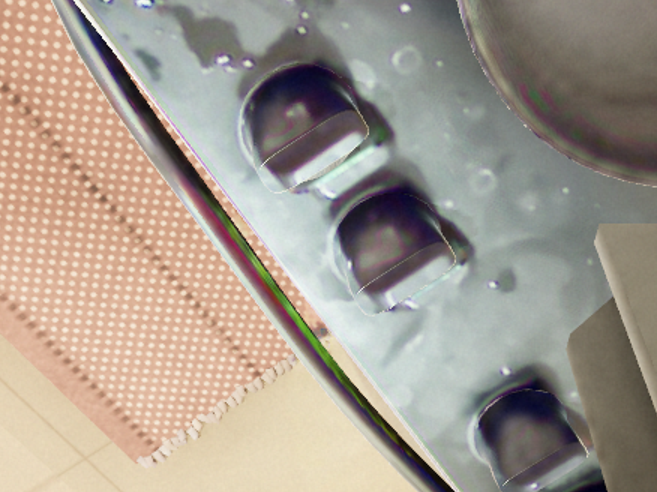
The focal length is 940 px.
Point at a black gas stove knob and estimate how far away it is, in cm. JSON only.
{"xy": [551, 446], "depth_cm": 39.5}
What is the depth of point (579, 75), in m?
0.305
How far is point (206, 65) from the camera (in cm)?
32.6
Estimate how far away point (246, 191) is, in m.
0.349
